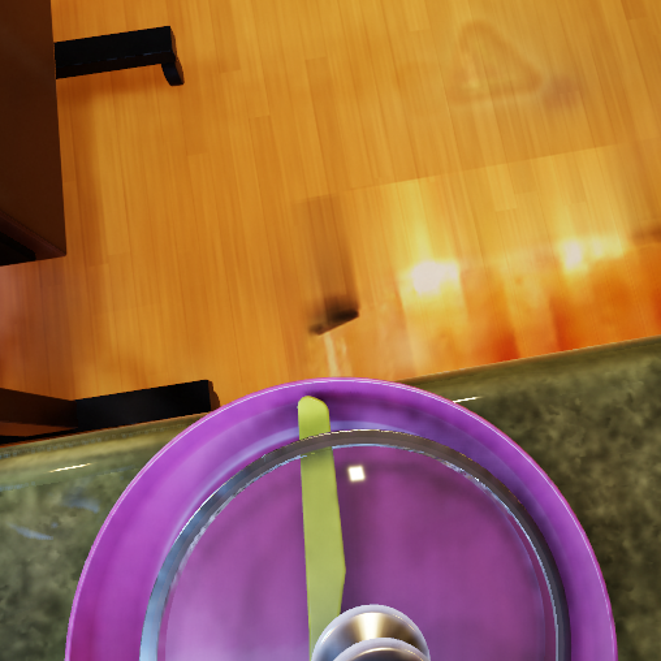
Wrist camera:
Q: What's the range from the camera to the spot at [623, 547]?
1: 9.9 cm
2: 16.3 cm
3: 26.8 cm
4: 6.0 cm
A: 2: 16.3 cm
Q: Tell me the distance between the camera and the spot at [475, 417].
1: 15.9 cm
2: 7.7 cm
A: 1: 15.9 cm
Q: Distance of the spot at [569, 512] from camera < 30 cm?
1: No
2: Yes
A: 2: Yes
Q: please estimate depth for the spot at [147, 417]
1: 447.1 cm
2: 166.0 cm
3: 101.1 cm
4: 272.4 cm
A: 3: 101.1 cm
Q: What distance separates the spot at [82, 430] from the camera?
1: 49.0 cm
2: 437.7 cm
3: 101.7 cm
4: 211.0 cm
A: 3: 101.7 cm
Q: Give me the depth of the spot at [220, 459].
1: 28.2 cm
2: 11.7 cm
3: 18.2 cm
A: 3: 18.2 cm
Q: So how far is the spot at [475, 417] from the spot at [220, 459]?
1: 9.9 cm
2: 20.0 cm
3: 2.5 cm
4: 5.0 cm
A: 1: 9.9 cm
